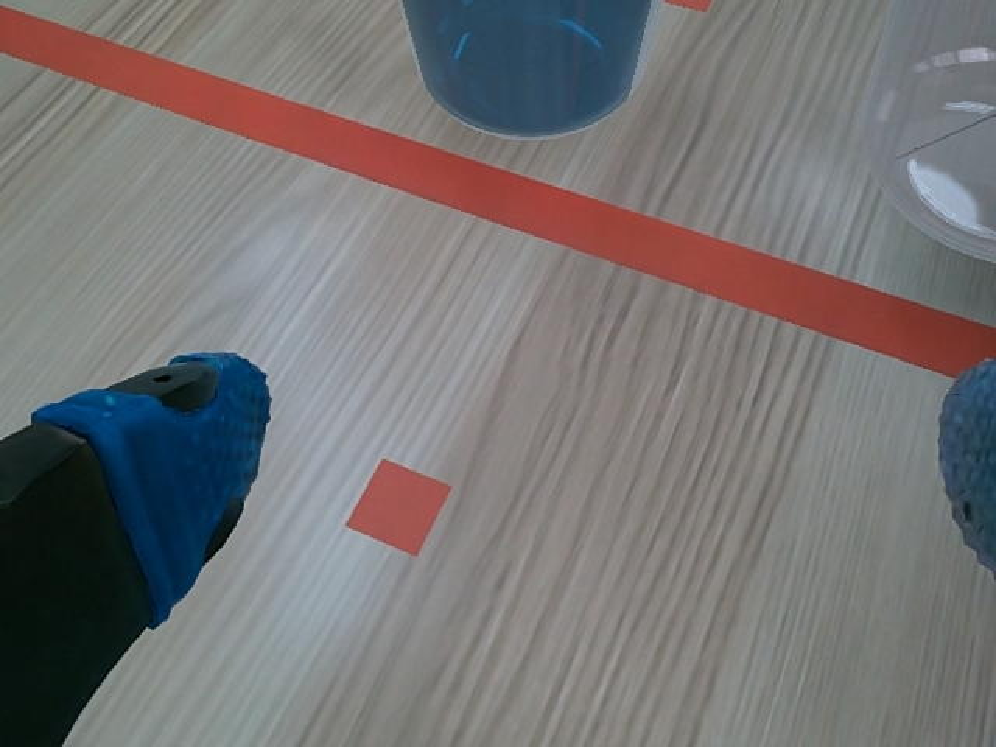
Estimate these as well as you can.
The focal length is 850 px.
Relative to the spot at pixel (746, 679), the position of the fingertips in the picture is higher.
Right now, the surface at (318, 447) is 11.7 centimeters from the gripper tips.
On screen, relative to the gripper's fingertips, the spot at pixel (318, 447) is lower.
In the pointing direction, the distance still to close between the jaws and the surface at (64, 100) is 17.9 centimeters.
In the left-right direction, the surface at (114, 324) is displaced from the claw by 13.0 centimeters left.
